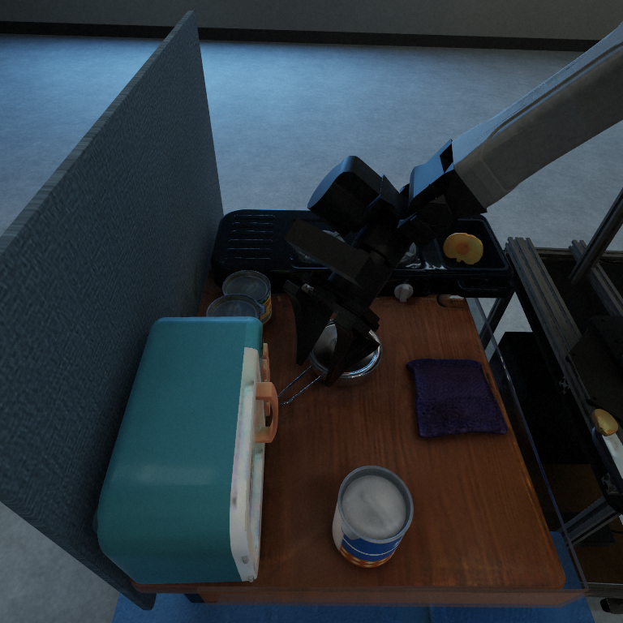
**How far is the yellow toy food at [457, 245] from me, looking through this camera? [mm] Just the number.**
699

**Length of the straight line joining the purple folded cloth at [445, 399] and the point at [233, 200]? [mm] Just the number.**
1815

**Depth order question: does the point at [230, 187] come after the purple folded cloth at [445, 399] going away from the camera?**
yep

